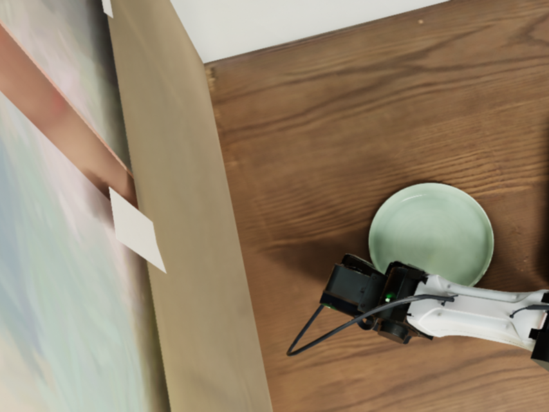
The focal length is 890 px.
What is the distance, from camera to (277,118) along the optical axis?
146.1cm

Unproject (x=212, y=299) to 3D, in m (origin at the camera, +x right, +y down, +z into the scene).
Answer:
(-0.074, 0.110, 1.058)

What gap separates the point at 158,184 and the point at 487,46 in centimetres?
74.9

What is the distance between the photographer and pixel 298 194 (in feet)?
4.63

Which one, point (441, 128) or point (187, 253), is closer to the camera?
point (187, 253)

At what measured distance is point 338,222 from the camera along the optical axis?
4.550 ft

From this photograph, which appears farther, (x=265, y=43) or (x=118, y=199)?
(x=265, y=43)

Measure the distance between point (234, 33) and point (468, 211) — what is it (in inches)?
18.51

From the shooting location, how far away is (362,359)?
131.2 centimetres

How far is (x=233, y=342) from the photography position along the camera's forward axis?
112.9 cm

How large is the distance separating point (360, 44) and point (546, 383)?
61.5cm

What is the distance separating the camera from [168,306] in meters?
0.81

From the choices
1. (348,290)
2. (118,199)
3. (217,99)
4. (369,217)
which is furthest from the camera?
(217,99)

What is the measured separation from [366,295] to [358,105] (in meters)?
0.43

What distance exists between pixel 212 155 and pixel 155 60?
0.30 meters

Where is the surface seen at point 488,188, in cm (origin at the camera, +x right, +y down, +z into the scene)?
(32.9, -2.7, 136.7)

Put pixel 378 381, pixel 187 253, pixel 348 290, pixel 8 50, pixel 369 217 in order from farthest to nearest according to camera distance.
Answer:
pixel 369 217 > pixel 378 381 > pixel 348 290 > pixel 187 253 > pixel 8 50

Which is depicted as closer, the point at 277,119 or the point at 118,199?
the point at 118,199

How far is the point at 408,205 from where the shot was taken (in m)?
1.37

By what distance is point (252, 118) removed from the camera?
1468mm

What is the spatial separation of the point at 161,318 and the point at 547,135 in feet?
2.72

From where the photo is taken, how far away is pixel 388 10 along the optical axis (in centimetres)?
147.4

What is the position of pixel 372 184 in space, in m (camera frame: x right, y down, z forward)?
(0.154, -0.034, 1.398)
